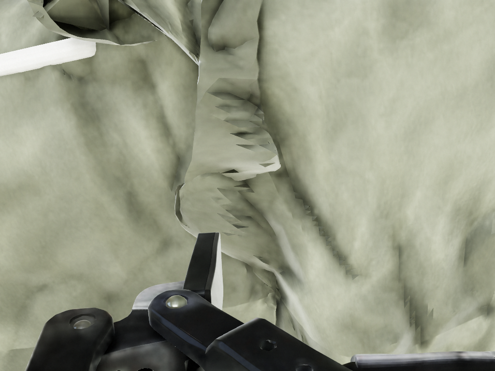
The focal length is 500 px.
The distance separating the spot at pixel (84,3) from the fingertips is 157 mm.
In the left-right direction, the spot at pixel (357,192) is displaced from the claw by 16 mm right.
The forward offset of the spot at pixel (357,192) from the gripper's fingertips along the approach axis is 65 mm.
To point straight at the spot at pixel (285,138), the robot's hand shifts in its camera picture up.
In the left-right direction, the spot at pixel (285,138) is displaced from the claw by 18 mm left.
